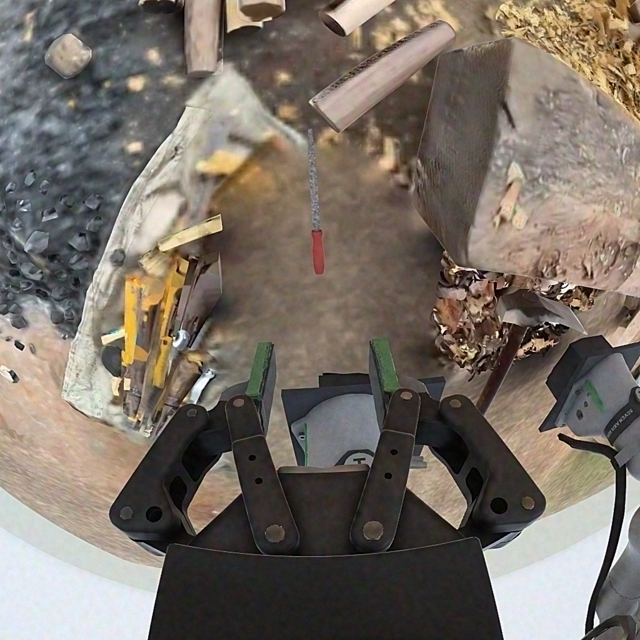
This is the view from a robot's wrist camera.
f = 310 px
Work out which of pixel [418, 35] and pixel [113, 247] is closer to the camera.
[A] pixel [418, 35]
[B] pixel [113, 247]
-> A
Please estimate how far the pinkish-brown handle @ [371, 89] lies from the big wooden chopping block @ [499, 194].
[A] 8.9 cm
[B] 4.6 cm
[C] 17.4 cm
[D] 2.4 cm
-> C
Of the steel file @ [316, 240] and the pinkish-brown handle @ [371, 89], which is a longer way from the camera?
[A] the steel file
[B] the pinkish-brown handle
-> A
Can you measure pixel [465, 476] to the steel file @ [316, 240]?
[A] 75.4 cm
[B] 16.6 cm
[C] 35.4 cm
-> C
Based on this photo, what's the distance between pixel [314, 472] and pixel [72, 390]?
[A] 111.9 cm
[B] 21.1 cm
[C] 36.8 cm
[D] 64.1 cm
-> D
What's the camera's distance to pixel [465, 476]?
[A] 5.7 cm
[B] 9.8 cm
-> B
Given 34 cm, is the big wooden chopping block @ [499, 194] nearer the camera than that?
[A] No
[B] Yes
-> B
